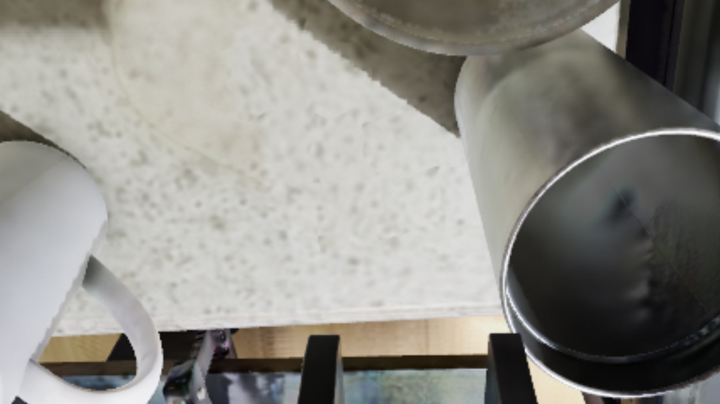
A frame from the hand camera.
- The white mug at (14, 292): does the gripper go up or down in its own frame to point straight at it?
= down
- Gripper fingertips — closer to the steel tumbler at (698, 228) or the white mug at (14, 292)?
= steel tumbler
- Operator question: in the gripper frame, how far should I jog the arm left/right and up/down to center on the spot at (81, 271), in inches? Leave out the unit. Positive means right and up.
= [-5.7, -2.3]
